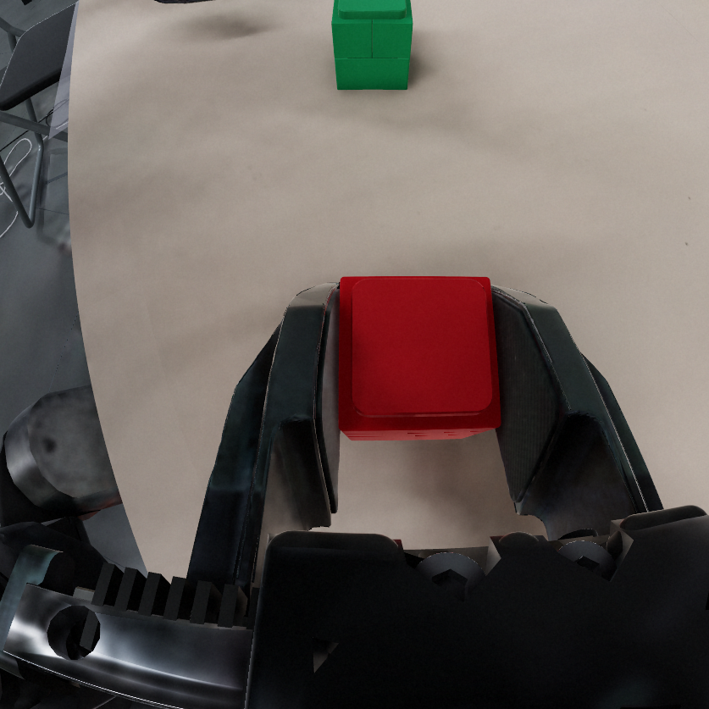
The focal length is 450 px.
Relative to the camera, the green block seen at (x=372, y=42) sits at a depth of 15.1 cm.
Relative to the camera, the red block seen at (x=400, y=387) sits at a depth of 8.2 cm.
Relative to the camera, point (x=208, y=463) sits at a depth of 14.2 cm.
